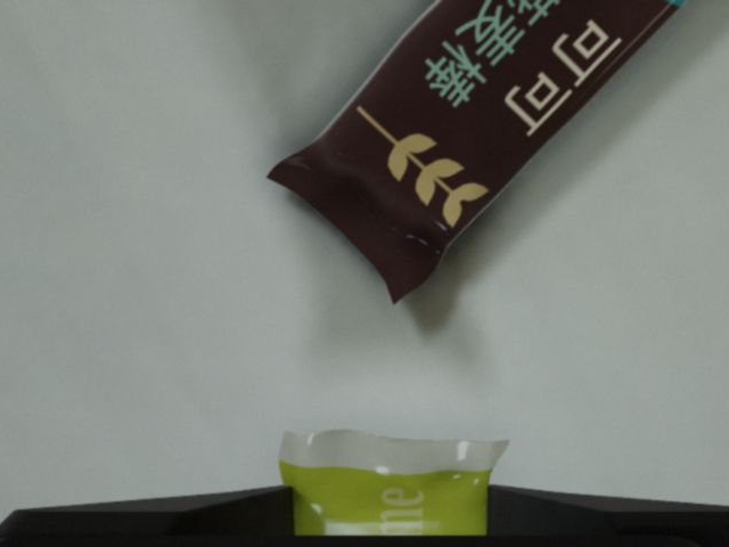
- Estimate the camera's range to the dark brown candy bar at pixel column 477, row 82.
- 148 millimetres from the camera.
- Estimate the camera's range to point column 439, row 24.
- 146 millimetres from the camera.
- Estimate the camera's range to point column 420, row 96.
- 150 millimetres from the camera.
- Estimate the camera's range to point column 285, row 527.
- 134 millimetres from the camera.
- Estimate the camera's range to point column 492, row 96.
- 149 millimetres from the camera.
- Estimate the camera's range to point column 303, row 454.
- 142 millimetres from the camera.
